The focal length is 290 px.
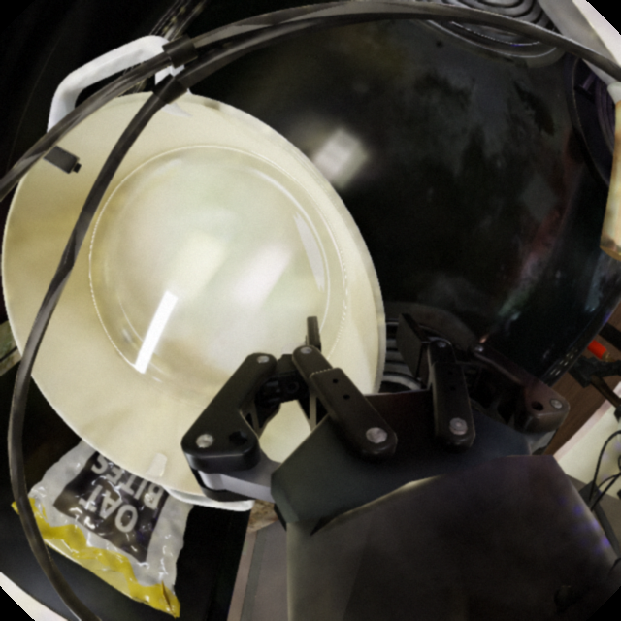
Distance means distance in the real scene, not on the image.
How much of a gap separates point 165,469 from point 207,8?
1.264ft

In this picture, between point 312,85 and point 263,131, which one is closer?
point 263,131

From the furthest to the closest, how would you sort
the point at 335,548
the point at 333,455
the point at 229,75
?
the point at 229,75 → the point at 333,455 → the point at 335,548

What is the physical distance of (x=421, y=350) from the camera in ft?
0.435

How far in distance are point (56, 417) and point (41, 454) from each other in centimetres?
6.8

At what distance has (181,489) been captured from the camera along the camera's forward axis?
16.9 cm

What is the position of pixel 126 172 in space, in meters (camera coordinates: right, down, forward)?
(-0.135, -0.101, 0.163)

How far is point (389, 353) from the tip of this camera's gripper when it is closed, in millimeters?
82

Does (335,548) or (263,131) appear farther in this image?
(263,131)

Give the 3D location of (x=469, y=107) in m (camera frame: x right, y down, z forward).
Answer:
(0.125, -0.160, 0.161)

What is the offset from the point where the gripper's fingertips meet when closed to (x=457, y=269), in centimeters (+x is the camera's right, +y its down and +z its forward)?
(9.4, -4.5, 4.4)

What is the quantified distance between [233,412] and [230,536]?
0.407 meters

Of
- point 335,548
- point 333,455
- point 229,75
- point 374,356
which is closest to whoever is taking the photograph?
point 335,548

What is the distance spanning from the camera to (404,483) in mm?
61

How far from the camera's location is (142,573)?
0.176 meters

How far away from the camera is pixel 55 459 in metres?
0.241

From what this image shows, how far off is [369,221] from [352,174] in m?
0.038

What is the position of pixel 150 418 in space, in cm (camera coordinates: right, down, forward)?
(-14.1, 9.5, 21.3)

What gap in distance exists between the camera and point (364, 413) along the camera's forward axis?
0.259 ft

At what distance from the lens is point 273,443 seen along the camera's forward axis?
0.197 m

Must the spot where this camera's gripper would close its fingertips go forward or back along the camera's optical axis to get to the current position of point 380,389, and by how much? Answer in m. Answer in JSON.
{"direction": "forward", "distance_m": 0.132}

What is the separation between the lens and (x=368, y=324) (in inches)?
5.25

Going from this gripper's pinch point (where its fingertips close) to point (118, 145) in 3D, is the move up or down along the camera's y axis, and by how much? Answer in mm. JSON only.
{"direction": "up", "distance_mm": 59}

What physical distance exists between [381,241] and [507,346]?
0.173m

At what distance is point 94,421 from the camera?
0.173 meters

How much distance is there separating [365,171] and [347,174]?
0.043 ft

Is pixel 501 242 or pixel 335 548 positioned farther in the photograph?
pixel 501 242
